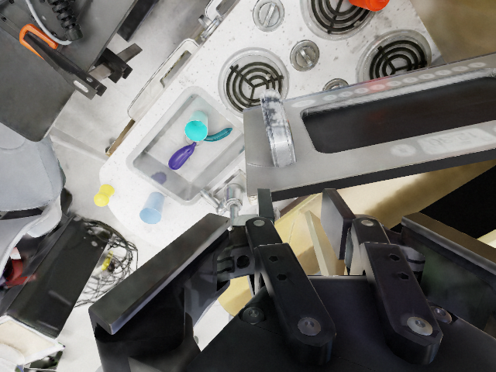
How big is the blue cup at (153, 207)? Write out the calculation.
True size ≈ 7.4 cm
Opposite edges: (146, 223), (161, 193)
Apparent size = sqrt((161 - 146)^2 + (223 - 193)^2) = 34 px
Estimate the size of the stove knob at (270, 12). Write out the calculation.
True size ≈ 3.5 cm
Opposite edges: (258, 17), (278, 10)
Apparent size = sqrt((278 - 258)^2 + (17 - 10)^2) = 21 px
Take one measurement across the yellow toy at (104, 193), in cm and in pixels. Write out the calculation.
True size ≈ 5.5 cm
Opposite edges: (97, 205), (110, 185)
Apparent size = sqrt((110 - 97)^2 + (205 - 185)^2) = 24 px
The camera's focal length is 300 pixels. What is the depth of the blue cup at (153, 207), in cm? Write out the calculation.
Distance from the camera = focal length * true size / apparent size = 300 * 7.4 / 34 = 65.3 cm
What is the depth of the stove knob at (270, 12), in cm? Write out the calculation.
Distance from the camera = focal length * true size / apparent size = 300 * 3.5 / 21 = 50.0 cm
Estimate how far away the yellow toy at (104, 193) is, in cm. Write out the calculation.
Distance from the camera = focal length * true size / apparent size = 300 * 5.5 / 24 = 68.8 cm
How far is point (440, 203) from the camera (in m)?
0.431
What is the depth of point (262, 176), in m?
0.234
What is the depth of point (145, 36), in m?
1.026
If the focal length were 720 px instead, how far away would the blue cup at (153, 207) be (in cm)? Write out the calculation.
Distance from the camera = focal length * true size / apparent size = 720 * 7.4 / 34 = 156.7 cm
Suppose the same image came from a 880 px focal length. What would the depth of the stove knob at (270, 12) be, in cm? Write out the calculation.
Distance from the camera = focal length * true size / apparent size = 880 * 3.5 / 21 = 146.7 cm
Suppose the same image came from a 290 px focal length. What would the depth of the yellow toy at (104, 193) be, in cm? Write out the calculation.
Distance from the camera = focal length * true size / apparent size = 290 * 5.5 / 24 = 66.5 cm
